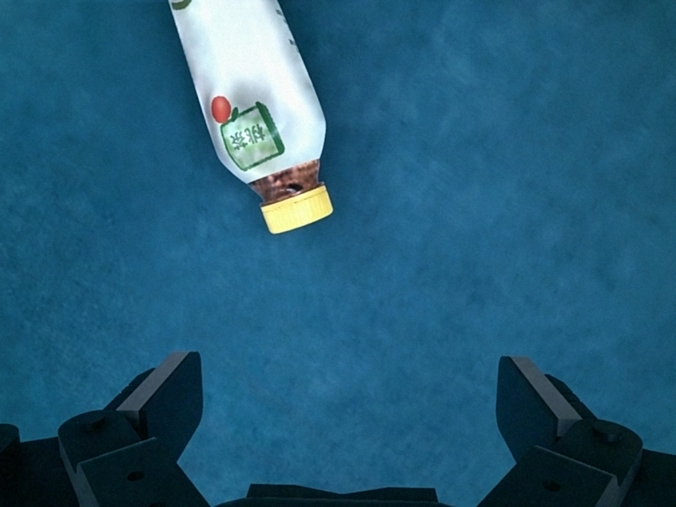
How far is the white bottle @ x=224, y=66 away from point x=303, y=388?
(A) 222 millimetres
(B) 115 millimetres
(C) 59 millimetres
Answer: (A)
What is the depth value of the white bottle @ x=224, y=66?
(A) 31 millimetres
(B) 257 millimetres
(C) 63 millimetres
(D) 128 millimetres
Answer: (B)
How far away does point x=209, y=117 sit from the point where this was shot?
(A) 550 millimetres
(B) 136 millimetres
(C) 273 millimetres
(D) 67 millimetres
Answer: (C)
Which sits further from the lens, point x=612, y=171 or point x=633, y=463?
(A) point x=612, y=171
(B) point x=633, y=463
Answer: (A)
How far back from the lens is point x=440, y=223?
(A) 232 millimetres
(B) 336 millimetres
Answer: (B)
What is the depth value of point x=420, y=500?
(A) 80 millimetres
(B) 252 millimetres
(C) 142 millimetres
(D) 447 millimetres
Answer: (A)
